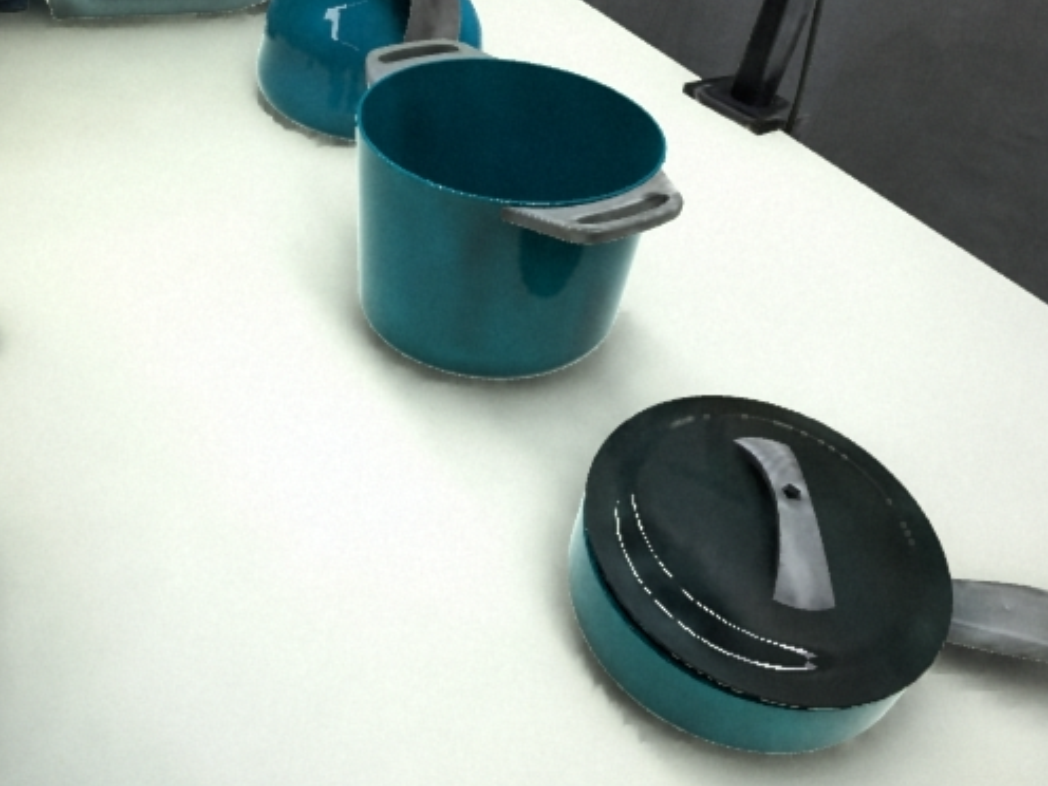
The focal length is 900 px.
The span of the teal pot at (482, 279) from edge to edge is 10 centimetres.
